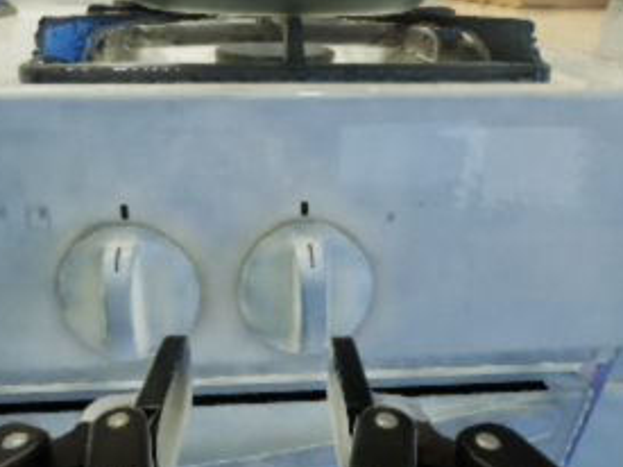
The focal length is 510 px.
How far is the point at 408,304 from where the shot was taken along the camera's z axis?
0.234 meters

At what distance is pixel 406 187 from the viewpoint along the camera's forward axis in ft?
0.723

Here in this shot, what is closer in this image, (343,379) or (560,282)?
(343,379)

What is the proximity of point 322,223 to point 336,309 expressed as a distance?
3.7 cm

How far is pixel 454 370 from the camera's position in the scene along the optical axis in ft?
0.935

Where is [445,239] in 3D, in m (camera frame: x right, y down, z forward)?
(0.057, 0.004, 0.229)

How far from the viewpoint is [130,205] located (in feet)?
0.671

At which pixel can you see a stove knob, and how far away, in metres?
[309,307], 0.194 metres

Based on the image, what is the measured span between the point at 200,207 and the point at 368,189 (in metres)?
0.070

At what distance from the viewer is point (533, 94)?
22.1 cm

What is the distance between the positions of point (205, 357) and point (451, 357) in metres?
0.116

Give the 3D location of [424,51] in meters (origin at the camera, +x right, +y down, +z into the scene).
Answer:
(0.080, -0.131, 0.402)

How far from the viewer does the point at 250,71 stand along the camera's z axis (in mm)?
244

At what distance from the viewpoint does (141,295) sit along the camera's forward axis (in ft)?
0.647

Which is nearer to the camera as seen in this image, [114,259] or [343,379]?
[343,379]

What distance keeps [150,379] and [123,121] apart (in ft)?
0.379

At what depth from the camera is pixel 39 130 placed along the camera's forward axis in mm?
192
